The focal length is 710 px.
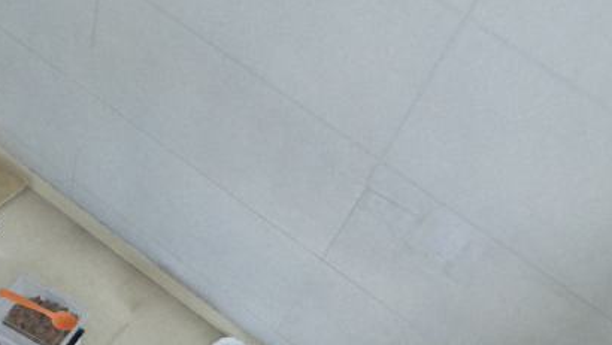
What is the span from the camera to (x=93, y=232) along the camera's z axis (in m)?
1.74

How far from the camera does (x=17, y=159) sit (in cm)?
174.6

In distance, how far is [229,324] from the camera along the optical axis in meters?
1.65

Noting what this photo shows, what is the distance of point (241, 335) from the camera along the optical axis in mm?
1651

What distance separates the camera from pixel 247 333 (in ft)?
5.37

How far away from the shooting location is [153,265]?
1682 mm

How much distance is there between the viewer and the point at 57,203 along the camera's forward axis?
1.75 m
